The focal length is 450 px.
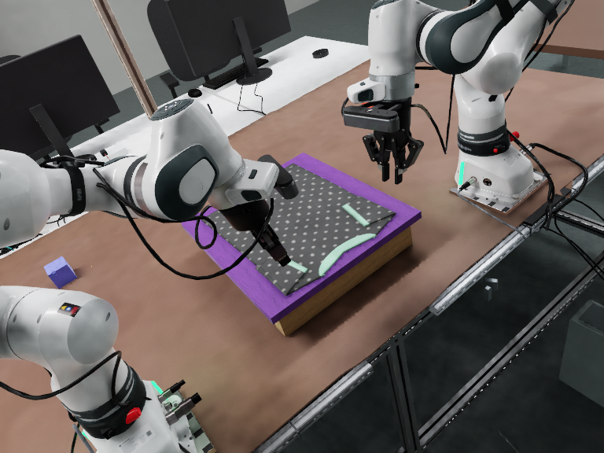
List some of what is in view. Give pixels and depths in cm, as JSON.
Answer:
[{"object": "board", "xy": [392, 244], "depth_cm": 109.7}, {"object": "blue block", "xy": [60, 273], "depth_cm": 133.9}]

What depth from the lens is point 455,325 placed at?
5.932ft

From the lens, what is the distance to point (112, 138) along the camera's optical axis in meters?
2.21

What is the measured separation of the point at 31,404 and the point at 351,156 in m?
1.13

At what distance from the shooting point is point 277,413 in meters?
0.88

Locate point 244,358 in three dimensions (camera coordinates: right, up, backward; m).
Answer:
(-0.125, -0.288, -0.995)

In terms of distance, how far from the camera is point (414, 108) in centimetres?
170.0

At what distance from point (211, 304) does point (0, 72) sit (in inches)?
53.88

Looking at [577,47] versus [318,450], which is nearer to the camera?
[318,450]

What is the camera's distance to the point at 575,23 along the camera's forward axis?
1.94 m

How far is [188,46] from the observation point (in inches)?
84.37

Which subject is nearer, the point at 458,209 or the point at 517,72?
the point at 517,72

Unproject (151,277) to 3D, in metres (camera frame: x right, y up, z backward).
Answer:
(-0.428, -0.144, -1.293)

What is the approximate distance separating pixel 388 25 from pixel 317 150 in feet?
2.71

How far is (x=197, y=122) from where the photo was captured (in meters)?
0.65

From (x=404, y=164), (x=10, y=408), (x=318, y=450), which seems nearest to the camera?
(x=404, y=164)

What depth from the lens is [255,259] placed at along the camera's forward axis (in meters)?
1.08

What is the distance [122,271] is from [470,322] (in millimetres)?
1306
